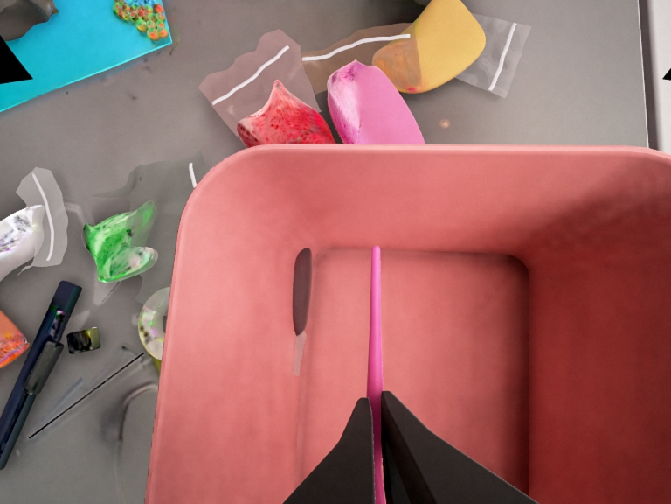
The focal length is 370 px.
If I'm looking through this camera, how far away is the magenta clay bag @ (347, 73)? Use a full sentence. From where the picture was taken, the magenta clay bag @ (347, 73) is about 195 mm away.
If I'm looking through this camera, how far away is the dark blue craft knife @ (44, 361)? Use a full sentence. From the viewpoint of this photo, the dark blue craft knife @ (44, 361) is 219 mm away.
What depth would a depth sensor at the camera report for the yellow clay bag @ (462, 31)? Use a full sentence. The distance between the lens and the yellow clay bag @ (462, 31) is 204 mm.
